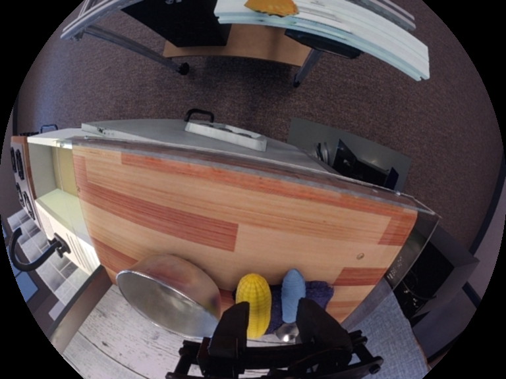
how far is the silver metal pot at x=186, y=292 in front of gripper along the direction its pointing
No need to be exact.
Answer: Looks like 1 cm.
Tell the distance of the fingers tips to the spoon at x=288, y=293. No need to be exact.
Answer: Around 4 cm, I'd say.
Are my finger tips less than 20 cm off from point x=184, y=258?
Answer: yes
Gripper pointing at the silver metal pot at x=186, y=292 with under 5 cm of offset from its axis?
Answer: no
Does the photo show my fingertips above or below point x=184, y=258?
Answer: In the photo, the fingertips are below point x=184, y=258.
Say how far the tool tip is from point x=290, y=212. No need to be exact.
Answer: 7 cm in a straight line.
